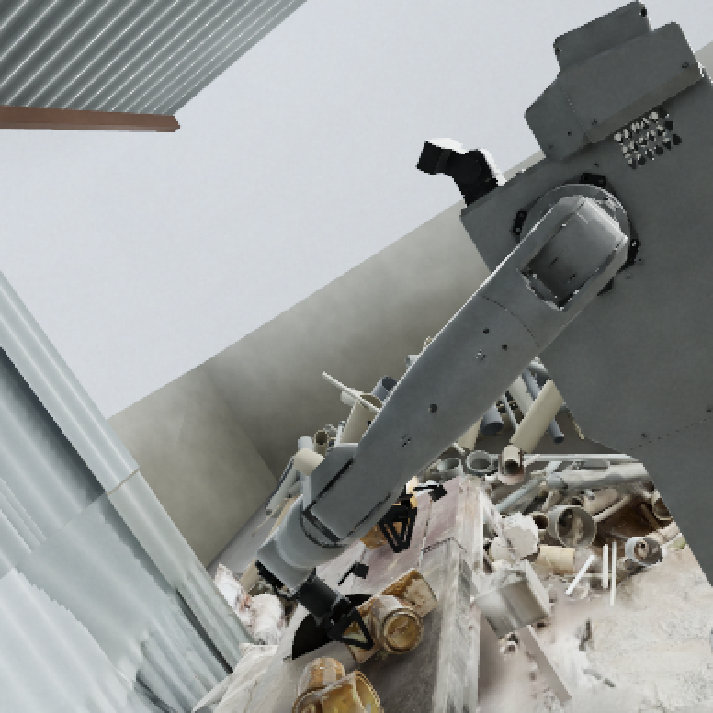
Question: How far is the brown elbow fitting at (326, 702) from where the picture was taken?
Answer: 997 mm

Question: How far is the pvc pipe offcut at (581, 524) from where the picture was taken?
Answer: 2591 mm

Question: How far is the stained pvc tee fitting at (397, 631) from where the picture was taken?
Answer: 1235 mm

